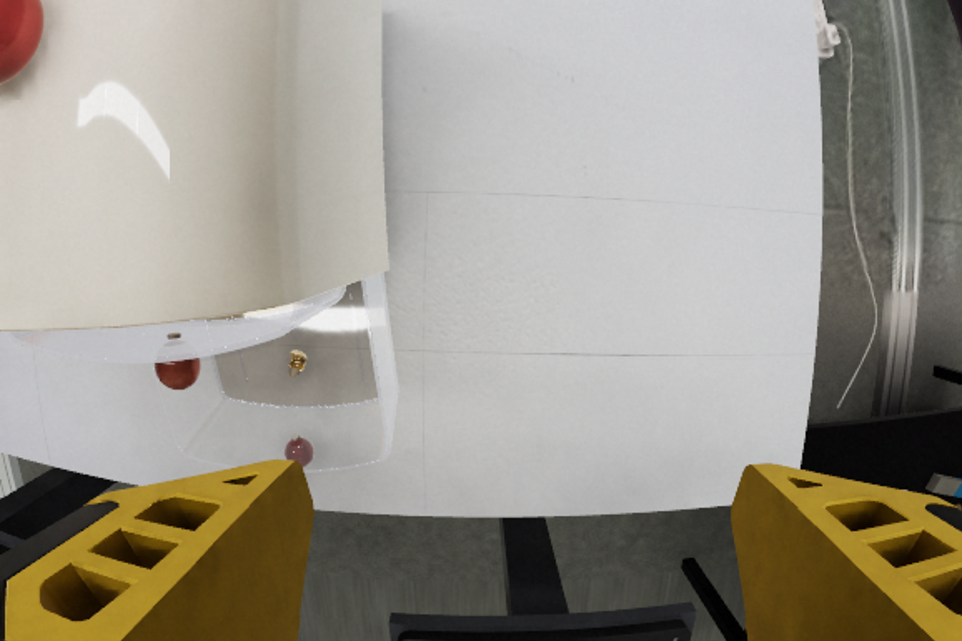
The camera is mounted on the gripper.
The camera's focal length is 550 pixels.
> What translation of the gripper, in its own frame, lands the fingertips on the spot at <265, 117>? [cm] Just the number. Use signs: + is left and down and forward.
[6.1, -5.8, 5.5]
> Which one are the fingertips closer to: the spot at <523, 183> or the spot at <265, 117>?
spot at <265, 117>
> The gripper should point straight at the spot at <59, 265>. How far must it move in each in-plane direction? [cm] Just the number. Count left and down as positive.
[10.1, -3.8]
